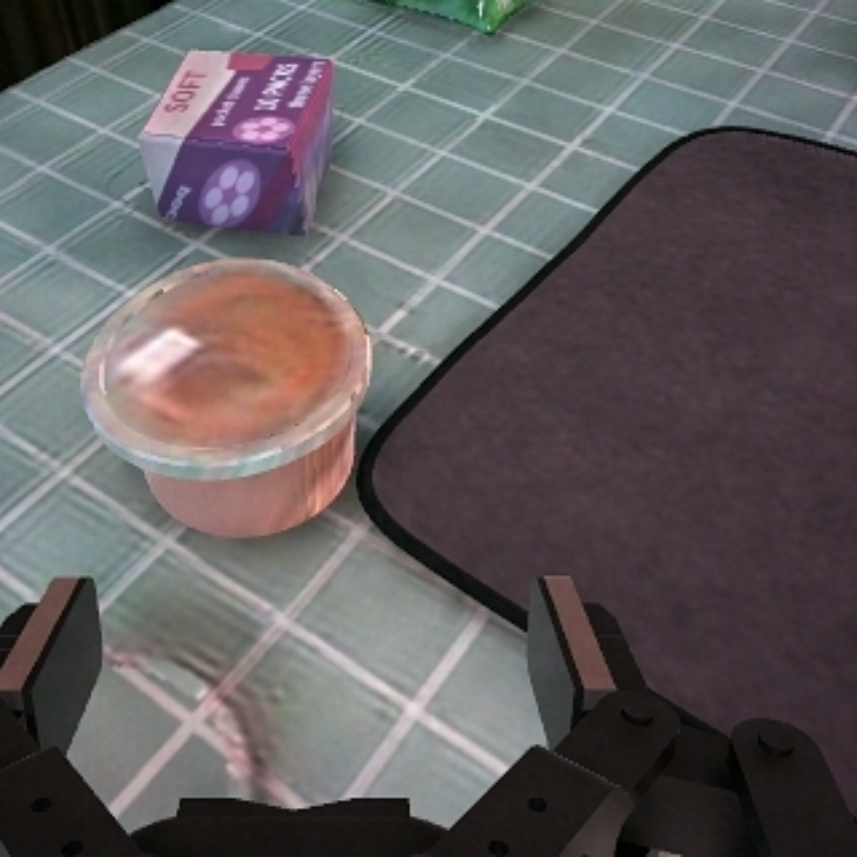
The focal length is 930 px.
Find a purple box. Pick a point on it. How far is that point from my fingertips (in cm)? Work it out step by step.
Where the fingertips would meet: at (315, 600), depth ≈ 19.0 cm
Purple box: at (250, 175), depth ≈ 37.6 cm
Forward = object depth - fingertip depth = 37.6 - 19.0 = 18.6 cm
Right of the fingertips ≈ -3.4 cm
Down from the fingertips ≈ -13.7 cm
Straight-line distance = √(forward² + right² + down²) = √(18.6² + (-3.4)² + (-13.7)²) = 23.3 cm
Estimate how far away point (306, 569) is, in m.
0.29
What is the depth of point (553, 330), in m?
0.35
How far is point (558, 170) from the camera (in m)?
0.43
